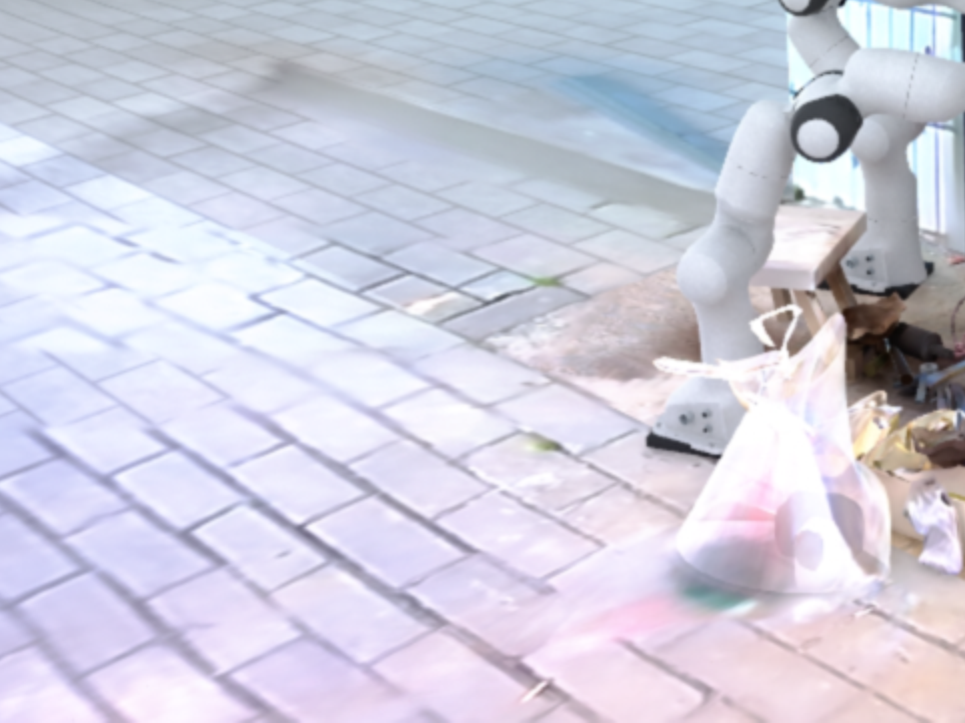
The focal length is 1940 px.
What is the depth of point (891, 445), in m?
3.21
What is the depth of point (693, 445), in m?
3.40
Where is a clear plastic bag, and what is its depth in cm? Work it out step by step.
Location: (777, 539)
Edges: (756, 320), (791, 592)
Size in pixels = √((791 - 756)² + (592 - 320)²) = 274 px
True size ≈ 42.3 cm
Distance from the camera = focal length × true size / size in pixels = 1940 × 42.3 / 274 = 299.5 cm
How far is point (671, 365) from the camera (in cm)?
303.9
